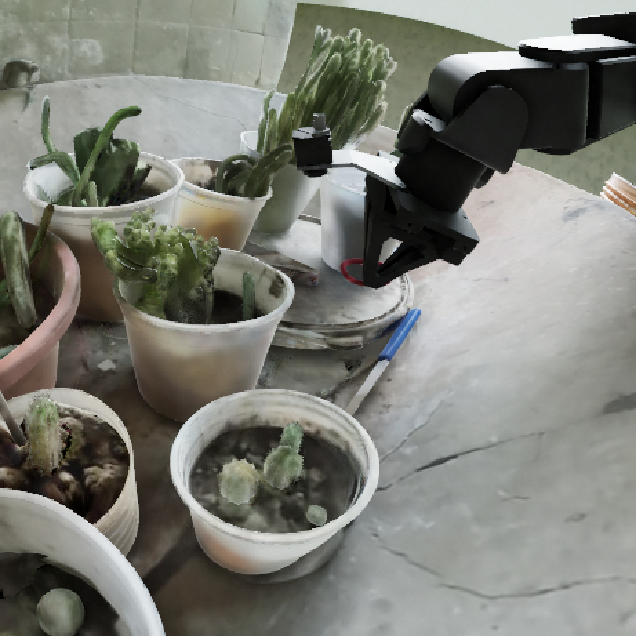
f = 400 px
closest to cam between the small pot seen at column 55, row 475 and the surface at column 280, row 509? -> The small pot seen at column 55, row 475.
I need the actual distance from the small pebble seen at column 55, row 609 to the white pot seen at column 202, row 352, not the on-screen one. A rough figure will do. Don't use digits. -> Fifteen centimetres.
please estimate depth for the white pot seen at column 202, row 352
A rough figure will do. Don't use digits. -> Twenty-one centimetres.
Need depth of the small pebble seen at column 55, row 609 from the camera. A rough figure will do. Don't use digits. -> Eight centimetres.
I need to know which is nearer the camera, the surface at column 406, row 162 or the surface at column 204, row 215. -> The surface at column 406, row 162.
Looking at this photo, is the surface at column 249, row 345 or the surface at column 117, row 438 farther from where the picture was taken? -> The surface at column 249, row 345.
